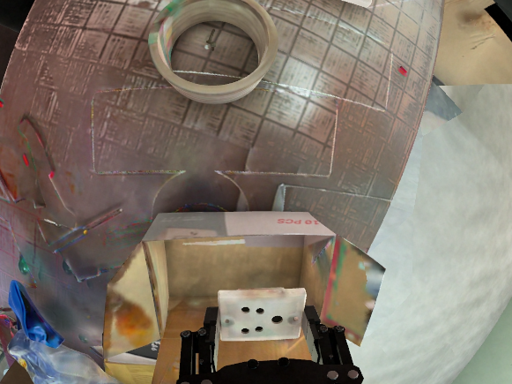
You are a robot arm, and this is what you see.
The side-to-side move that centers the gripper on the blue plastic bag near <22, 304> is 24.5 centimetres left.
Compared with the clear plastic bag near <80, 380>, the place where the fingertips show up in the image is higher.
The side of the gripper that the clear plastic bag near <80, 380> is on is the left.
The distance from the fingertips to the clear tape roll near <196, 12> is 24.3 centimetres.
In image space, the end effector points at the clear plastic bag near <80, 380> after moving down.
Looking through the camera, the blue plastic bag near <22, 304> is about 18.8 centimetres away.
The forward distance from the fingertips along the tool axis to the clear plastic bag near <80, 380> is 1.1 centimetres.
